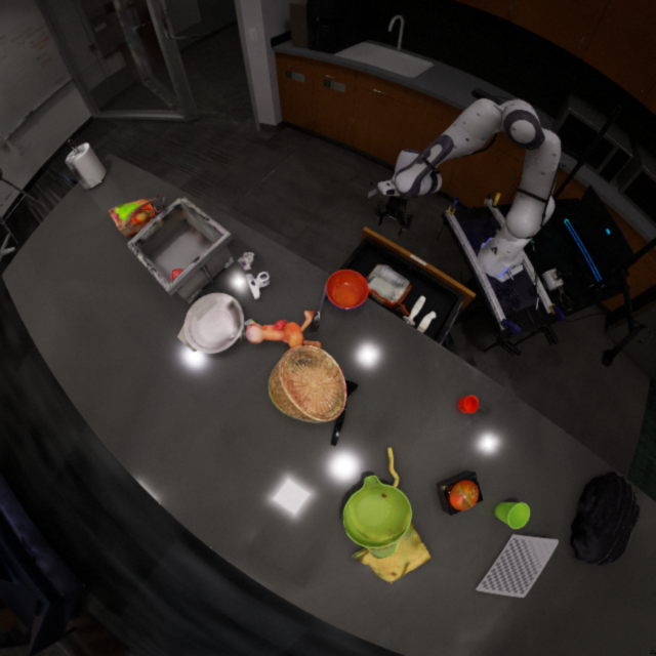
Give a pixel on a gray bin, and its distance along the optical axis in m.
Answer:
[163, 250], 1.130 m

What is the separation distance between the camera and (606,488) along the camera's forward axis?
73.9cm

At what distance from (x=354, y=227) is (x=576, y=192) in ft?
5.307

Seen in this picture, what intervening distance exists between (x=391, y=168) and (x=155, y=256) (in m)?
2.131

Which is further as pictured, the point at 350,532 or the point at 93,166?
the point at 93,166

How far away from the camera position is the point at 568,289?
45.48 inches

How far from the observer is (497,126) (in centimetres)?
68.7

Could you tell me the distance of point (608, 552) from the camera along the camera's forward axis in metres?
0.633

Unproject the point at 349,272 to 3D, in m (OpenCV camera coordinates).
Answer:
(0.070, -0.185, 1.050)

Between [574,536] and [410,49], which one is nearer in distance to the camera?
[574,536]

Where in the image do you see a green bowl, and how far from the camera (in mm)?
[366,515], 826 mm

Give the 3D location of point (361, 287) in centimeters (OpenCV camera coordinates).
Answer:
(11.1, -13.5, 105.6)

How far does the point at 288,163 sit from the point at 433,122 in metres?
1.279

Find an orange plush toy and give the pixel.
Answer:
(290, 336)

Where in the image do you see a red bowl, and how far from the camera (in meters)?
[351,286], 1.074 meters

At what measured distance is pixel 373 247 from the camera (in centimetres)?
124.3

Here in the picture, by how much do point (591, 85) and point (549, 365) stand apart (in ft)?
6.758

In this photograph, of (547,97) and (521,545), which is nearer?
(521,545)

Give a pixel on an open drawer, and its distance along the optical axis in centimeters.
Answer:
(456, 295), 115.5 centimeters

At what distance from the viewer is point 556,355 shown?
1943mm

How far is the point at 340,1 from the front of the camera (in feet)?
4.482

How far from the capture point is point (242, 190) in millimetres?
2406
